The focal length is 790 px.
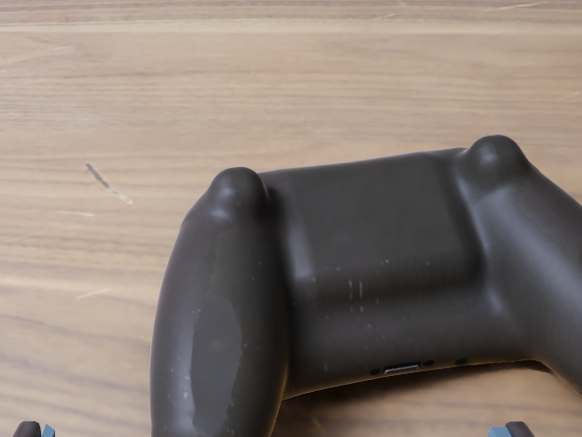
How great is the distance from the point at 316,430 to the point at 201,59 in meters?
0.216

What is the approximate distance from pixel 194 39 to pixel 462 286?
8.85 inches

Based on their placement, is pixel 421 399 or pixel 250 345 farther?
pixel 421 399

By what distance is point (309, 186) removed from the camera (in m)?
0.266

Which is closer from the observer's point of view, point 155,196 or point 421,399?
point 421,399

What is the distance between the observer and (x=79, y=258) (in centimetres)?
32.6

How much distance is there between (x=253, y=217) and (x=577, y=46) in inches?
8.36

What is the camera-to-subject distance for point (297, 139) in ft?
1.178

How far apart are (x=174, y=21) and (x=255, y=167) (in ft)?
0.432

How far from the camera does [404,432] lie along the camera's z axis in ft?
0.860

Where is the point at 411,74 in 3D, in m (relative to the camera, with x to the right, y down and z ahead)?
(0.057, -0.069, 0.380)

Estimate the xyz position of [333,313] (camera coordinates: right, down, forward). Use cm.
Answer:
(1.3, 3.0, 25.4)

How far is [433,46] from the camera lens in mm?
392

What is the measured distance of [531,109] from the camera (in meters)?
0.355

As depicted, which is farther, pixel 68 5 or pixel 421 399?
pixel 68 5

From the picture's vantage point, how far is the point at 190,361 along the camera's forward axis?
217 mm

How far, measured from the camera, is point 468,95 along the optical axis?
1.199 feet
